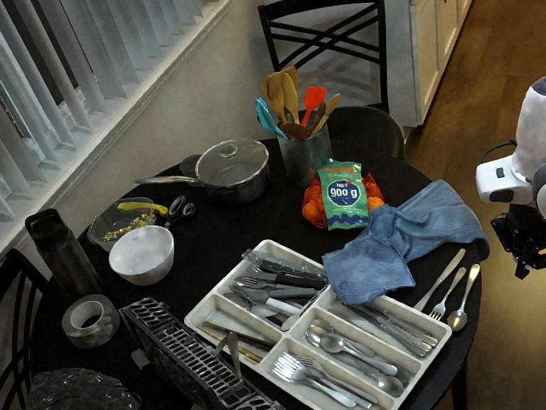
Of the grey dishwasher cutlery basket at (x=196, y=368) and the utensil holder at (x=313, y=152), the more remote from the camera is the utensil holder.
Relative to the camera, the white bowl at (x=137, y=255) sits at a depth of 1.6 meters.
distance from the grey dishwasher cutlery basket at (x=196, y=368) to the chair at (x=377, y=134) is roughly 1.2 meters
From where the picture was taken, the chair at (x=377, y=134) is about 2.2 meters away.
The camera's distance to the knife at (x=420, y=307) comes out to 1.3 meters.
Measured from the camera, the closer of the surface at (x=338, y=162) and the blue towel at (x=362, y=268) is the blue towel at (x=362, y=268).
The distance from the camera to the surface at (x=221, y=257) is 1.6 meters.
Measured from the camera, the closer of the surface at (x=133, y=277) and the surface at (x=124, y=108) is the surface at (x=133, y=277).
